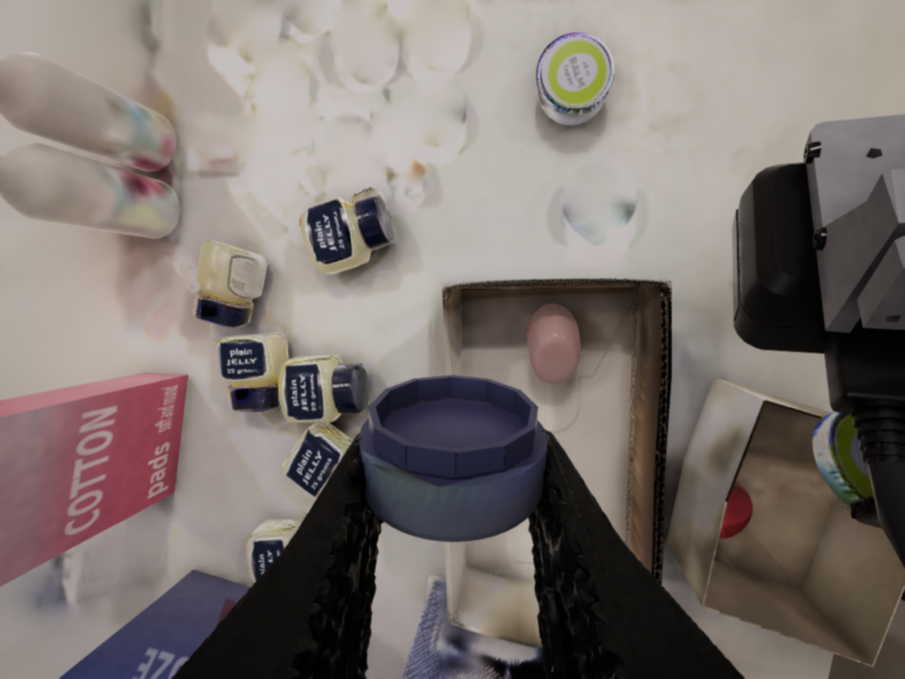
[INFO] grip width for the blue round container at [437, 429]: 3.4 centimetres
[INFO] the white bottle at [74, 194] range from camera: 25.2 centimetres
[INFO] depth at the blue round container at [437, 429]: 9.8 centimetres
